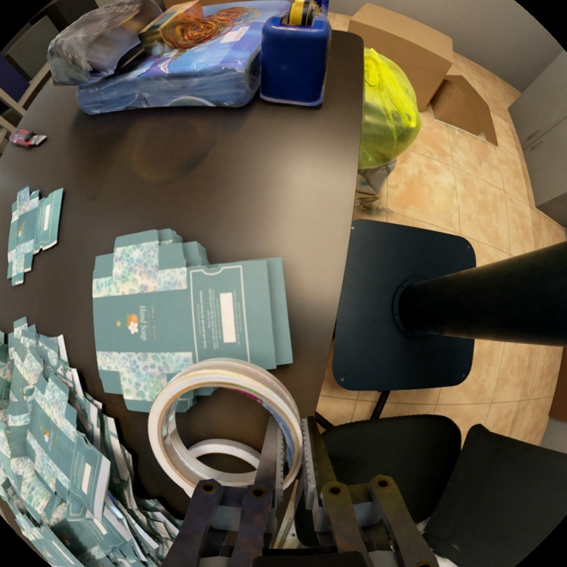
the depth at the white tape roll @ [181, 475]? (Unit: centimeters) No need to be exact. Format: JSON
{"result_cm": 11}
Estimate the distance from the camera to the blue tape dispenser @ [283, 42]. (Unit: centimeters) No need to be exact. Format: JSON
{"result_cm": 16}
How much further from the camera does pixel [344, 335] appear to be than pixel [316, 102]? (Unit: centimeters) No need to be exact. Format: JSON
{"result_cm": 48}
How far is pixel [57, 226] from where the picture was taken? (Unit: centimeters) No need to be exact. Format: JSON
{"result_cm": 22}
How much more depth does pixel [414, 82] have than pixel [305, 276]? (Unit: centimeters) No need to be exact. Format: JSON
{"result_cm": 71}
Estimate the distance from the camera to pixel [97, 486]. (Unit: centimeters) No need to be exact. Format: JSON
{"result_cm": 13}
